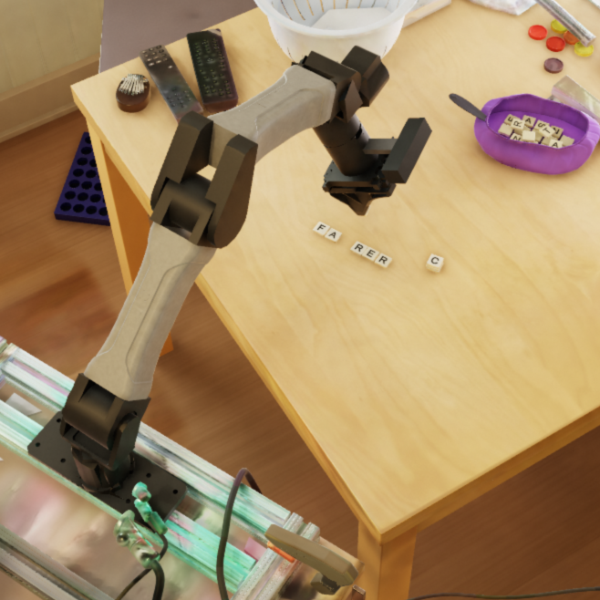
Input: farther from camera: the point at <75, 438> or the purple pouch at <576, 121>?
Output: purple pouch at <576, 121>
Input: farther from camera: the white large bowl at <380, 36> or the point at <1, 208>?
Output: point at <1, 208>
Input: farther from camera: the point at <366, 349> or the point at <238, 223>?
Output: point at <366, 349>
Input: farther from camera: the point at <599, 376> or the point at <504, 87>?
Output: point at <504, 87>
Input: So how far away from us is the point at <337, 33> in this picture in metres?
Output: 1.76
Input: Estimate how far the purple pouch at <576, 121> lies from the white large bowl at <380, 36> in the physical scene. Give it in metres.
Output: 0.32
